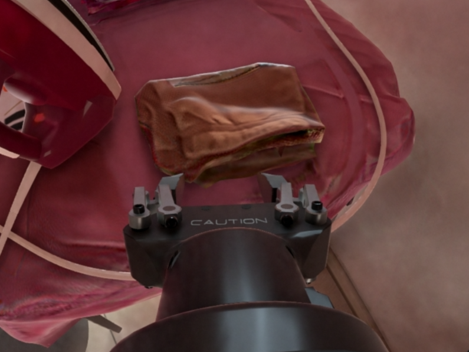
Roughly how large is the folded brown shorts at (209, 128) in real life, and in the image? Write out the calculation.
Actual size ~ 16.1 cm
Edge pixels: (146, 139), (316, 111)
Apparent size = sqrt((316 - 146)**2 + (139 - 111)**2) = 172 px
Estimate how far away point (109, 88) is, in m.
0.247
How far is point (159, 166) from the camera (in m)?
0.234
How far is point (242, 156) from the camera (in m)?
0.241
